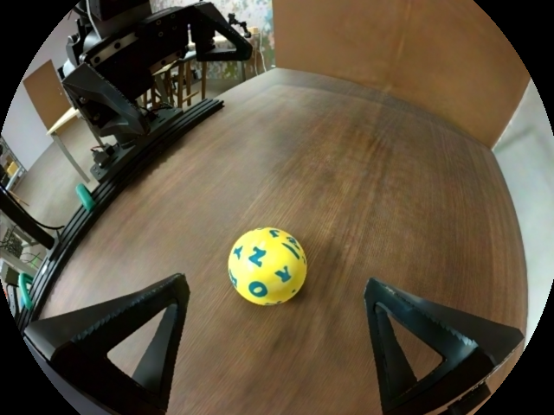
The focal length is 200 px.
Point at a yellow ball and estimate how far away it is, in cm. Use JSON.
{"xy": [274, 260], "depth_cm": 13.1}
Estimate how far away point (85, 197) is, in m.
0.210
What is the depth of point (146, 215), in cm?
22.9
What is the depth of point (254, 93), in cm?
43.3
